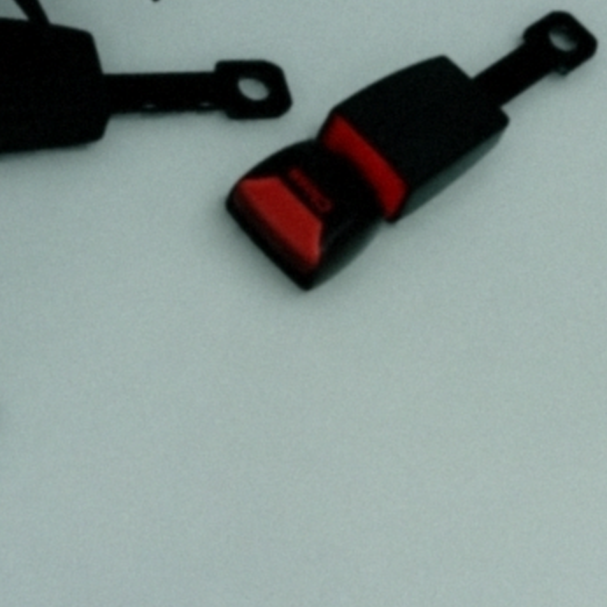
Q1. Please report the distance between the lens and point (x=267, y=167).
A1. 25.7 inches.

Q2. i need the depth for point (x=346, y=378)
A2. 25.5 inches.

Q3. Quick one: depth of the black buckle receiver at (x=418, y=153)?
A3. The depth is 26.4 inches.

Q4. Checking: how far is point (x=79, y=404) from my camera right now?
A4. Point (x=79, y=404) sits about 24.2 inches away.

